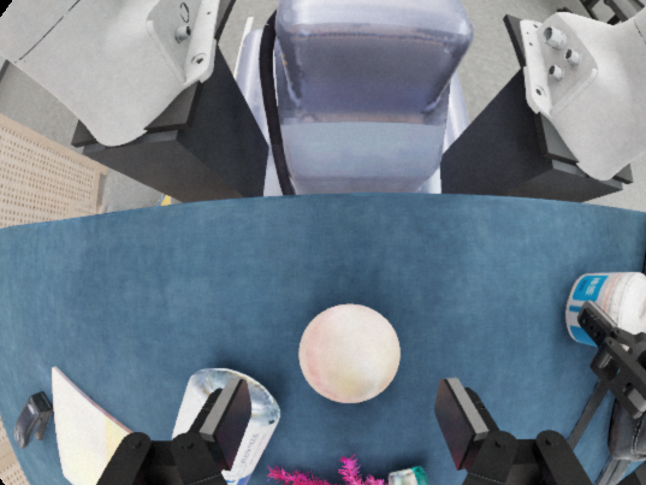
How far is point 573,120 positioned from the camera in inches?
6.89

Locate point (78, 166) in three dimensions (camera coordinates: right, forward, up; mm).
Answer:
(-989, 817, 307)

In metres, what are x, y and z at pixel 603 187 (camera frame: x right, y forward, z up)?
(0.329, 0.212, 0.069)

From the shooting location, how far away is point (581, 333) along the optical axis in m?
0.167

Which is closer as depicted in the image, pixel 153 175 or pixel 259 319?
pixel 259 319

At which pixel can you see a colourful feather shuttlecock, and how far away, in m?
(414, 481), 0.156 m

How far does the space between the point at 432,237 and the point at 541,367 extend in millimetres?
168

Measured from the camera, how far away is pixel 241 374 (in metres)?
0.187

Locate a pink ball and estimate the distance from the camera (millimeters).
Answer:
[353, 356], 138 millimeters

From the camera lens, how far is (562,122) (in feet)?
0.614

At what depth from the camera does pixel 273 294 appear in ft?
0.669

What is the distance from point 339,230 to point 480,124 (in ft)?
1.055

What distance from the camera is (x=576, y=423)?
0.174 m

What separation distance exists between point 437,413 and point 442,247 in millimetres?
129

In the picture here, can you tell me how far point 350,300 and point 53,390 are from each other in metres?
0.372

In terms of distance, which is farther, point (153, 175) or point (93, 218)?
point (153, 175)

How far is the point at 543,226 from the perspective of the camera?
7.86 inches

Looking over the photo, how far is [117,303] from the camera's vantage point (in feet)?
0.684

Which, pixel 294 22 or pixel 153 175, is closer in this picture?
pixel 294 22
